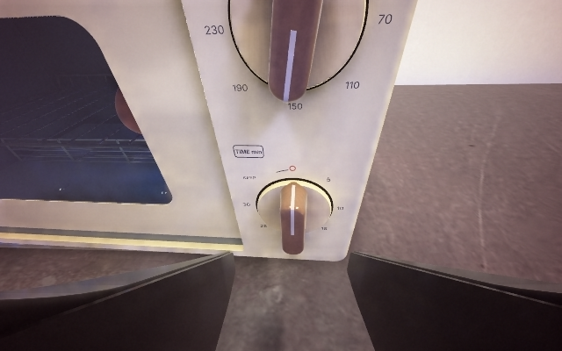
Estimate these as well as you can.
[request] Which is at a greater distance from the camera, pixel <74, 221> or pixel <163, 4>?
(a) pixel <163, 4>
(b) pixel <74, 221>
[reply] (b)
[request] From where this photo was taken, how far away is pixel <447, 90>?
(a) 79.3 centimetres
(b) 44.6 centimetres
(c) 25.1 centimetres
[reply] (b)
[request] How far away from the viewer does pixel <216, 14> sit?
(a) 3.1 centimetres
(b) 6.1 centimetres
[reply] (b)
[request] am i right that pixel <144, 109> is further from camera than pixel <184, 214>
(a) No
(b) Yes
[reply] (a)
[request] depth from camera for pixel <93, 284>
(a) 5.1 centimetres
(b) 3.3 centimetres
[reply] (b)
